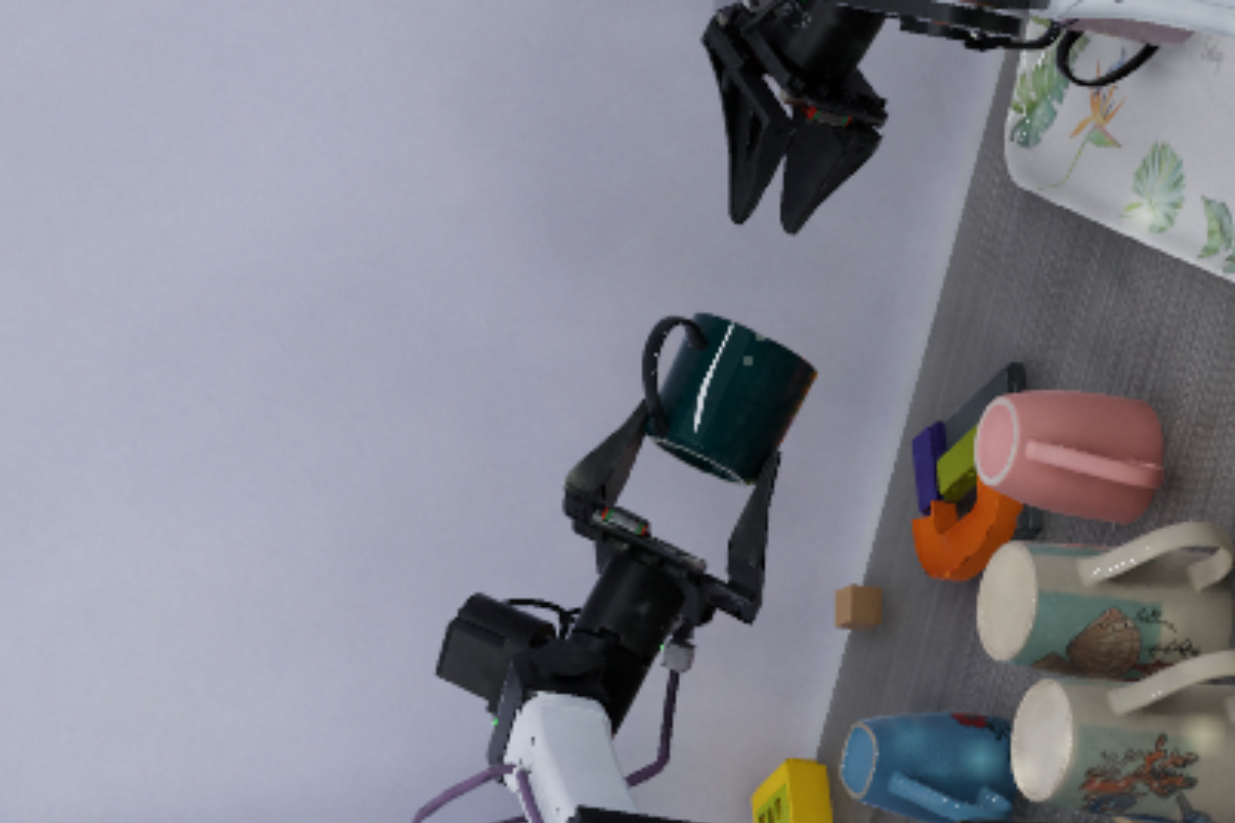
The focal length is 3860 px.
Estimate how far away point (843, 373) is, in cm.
283.7
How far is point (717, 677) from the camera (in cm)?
289.1
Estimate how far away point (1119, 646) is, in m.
2.379
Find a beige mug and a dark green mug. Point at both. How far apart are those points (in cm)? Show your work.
Beige mug: at (1218, 781), depth ≈ 233.6 cm
Dark green mug: at (732, 373), depth ≈ 244.5 cm
Offset in the image plane ≈ 39.6 cm
Depth offset = 244.5 - 233.6 = 10.9 cm
Total distance = √(offset in the image plane² + depth offset²) = √(39.6² + 10.9²) = 41.1 cm
